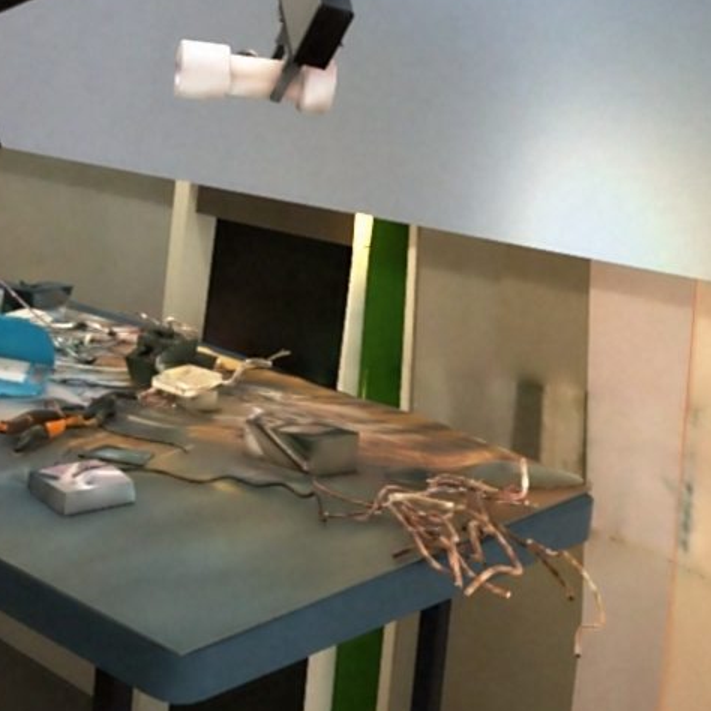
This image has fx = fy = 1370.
Q1. How much deeper does the black electrical block at x=164, y=354 sit in the image than point x=513, y=488? Reply in plain English.
A1. Along the optical axis, the black electrical block at x=164, y=354 is offset behind point x=513, y=488 by 1.1 feet.

Q2. Camera distance of the flat box at x=98, y=483? Reply in plain English.
A2. The photo places the flat box at x=98, y=483 at a depth of 4.1 feet.

Q3. Depth to the white dumbbell-shaped cylinder at x=242, y=77, please. Reply in plain English.
A3. The camera's distance to the white dumbbell-shaped cylinder at x=242, y=77 comes out to 5.4 feet.

Q4. Point x=339, y=23 — depth? Reply in plain English.
A4. The distance from the camera to point x=339, y=23 is 5.0 feet.

Q5. Between the white dumbbell-shaped cylinder at x=242, y=77 and the black electrical block at x=164, y=354, what's the distance? Reply in plain English.
A5. The segment joining the white dumbbell-shaped cylinder at x=242, y=77 and the black electrical block at x=164, y=354 has a length of 1.2 feet.

Q6. Based on this photo, what's the distance between the flat box at x=98, y=483 and point x=339, y=23? Reply in plain English.
A6. As the crow flies, the flat box at x=98, y=483 to point x=339, y=23 is 2.0 feet.

Q7. Let me know the depth of point x=84, y=423. Reply in plain English.
A7. The depth of point x=84, y=423 is 4.8 feet.

Q8. Give an estimate of the distance between point x=557, y=483 and point x=164, y=374. Reply in plain English.
A8. A straight line from point x=557, y=483 to point x=164, y=374 would be 1.6 feet long.

